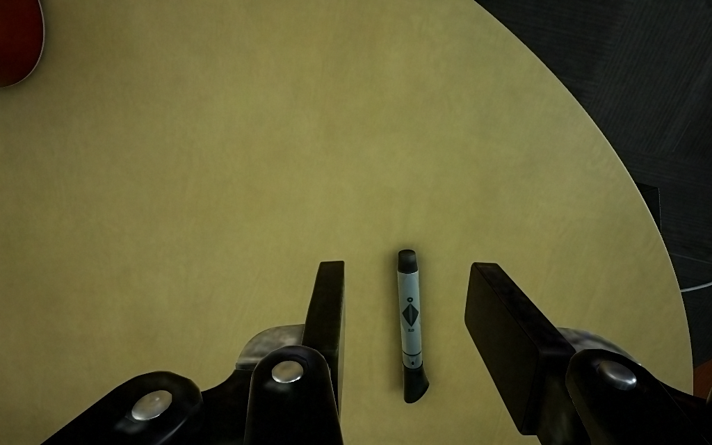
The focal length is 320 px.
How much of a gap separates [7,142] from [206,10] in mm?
171

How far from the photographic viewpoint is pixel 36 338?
27.6cm

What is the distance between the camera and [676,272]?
39.66 inches

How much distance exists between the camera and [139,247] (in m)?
0.242

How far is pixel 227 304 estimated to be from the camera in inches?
10.11

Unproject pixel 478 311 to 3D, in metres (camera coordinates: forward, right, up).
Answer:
(0.087, 0.033, -0.024)

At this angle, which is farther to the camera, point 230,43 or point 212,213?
point 212,213

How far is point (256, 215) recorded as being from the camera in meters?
0.230

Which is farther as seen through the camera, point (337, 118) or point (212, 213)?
point (212, 213)

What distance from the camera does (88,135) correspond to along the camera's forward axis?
0.707 ft

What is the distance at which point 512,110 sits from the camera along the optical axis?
200mm

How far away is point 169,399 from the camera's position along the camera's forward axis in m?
0.045

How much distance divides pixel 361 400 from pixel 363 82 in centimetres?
26.3

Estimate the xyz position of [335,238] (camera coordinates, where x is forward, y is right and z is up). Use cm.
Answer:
(23.4, -1.5, -1.2)

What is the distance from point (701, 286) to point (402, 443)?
49.34 inches

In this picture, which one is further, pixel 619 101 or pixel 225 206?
pixel 619 101

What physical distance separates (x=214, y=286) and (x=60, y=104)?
15.9 centimetres
